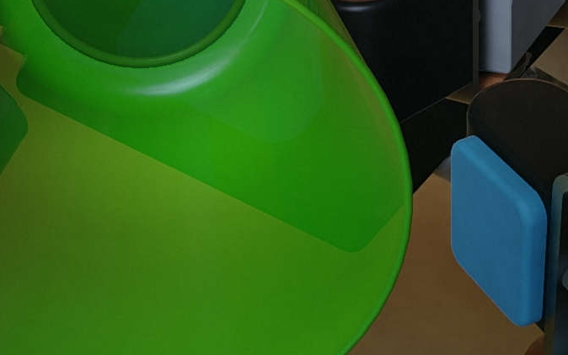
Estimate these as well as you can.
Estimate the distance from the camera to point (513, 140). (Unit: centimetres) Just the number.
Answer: 16.6
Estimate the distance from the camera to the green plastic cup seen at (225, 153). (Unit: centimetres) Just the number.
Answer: 23.2
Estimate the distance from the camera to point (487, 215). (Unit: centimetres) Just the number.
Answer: 16.7
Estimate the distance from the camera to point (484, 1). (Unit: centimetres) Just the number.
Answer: 23.1
